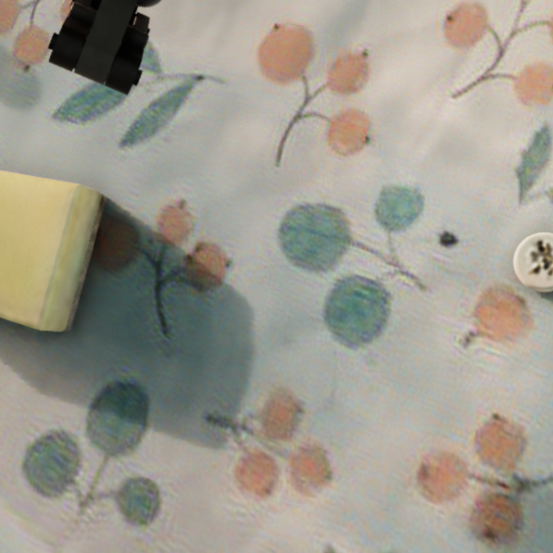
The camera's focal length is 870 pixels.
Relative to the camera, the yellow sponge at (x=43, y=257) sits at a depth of 39.8 centimetres.
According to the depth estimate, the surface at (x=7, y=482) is 42.5 centimetres from the camera.
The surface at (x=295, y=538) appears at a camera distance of 38.6 centimetres.
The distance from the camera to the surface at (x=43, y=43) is 44.4 centimetres.
